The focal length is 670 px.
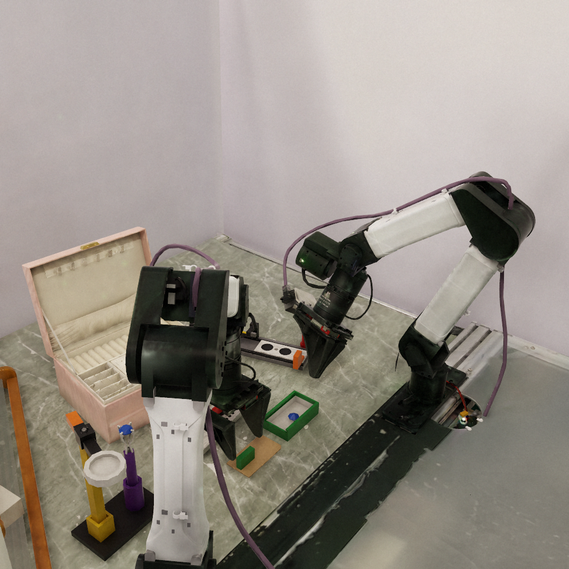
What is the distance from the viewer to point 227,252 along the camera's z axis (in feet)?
5.564

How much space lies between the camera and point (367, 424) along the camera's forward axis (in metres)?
1.152

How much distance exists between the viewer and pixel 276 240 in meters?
1.732

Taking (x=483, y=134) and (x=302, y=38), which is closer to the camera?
(x=483, y=134)

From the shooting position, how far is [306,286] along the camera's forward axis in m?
1.557

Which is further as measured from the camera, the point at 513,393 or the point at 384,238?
the point at 513,393

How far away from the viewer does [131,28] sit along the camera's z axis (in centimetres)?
137.8

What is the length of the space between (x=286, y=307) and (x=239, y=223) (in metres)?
0.581

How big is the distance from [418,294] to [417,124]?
0.384 metres

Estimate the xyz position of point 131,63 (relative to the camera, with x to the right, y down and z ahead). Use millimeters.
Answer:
(-321, -464, 1405)

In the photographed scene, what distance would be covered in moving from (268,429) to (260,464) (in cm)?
8.1

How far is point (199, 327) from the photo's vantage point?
66.9 centimetres

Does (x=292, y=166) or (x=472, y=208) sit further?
(x=292, y=166)

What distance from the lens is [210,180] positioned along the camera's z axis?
67.68 inches

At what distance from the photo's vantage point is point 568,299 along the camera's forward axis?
50.97 inches

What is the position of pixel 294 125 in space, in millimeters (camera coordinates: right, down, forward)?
(23, -370, 1553)

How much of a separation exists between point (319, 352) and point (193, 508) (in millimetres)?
516
